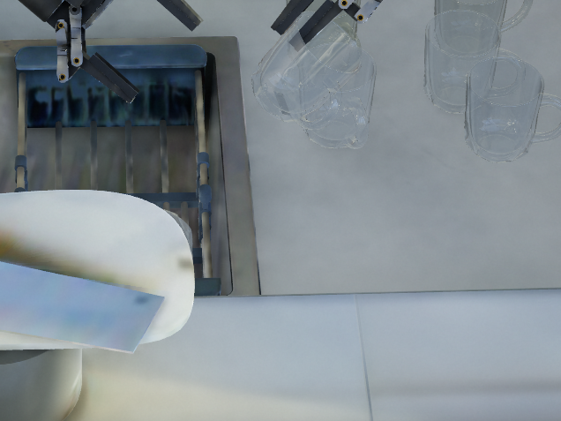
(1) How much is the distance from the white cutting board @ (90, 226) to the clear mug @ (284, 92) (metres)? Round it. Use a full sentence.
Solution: The distance from the white cutting board @ (90, 226) to the clear mug @ (284, 92) is 0.3m.
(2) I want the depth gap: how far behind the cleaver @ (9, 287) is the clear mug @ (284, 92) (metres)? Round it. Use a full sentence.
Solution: The depth of the clear mug @ (284, 92) exceeds that of the cleaver @ (9, 287) by 0.3m.
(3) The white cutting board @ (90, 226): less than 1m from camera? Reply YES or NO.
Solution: NO.
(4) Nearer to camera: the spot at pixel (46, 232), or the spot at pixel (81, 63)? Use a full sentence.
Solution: Between the spot at pixel (46, 232) and the spot at pixel (81, 63), the one closer to the camera is the spot at pixel (46, 232).
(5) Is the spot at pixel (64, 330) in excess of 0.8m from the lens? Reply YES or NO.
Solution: YES.
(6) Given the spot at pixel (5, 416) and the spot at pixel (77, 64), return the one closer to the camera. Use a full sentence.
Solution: Of the spot at pixel (5, 416) and the spot at pixel (77, 64), the one in front from the camera's view is the spot at pixel (5, 416).
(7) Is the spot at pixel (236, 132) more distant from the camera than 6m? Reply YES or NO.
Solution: NO.
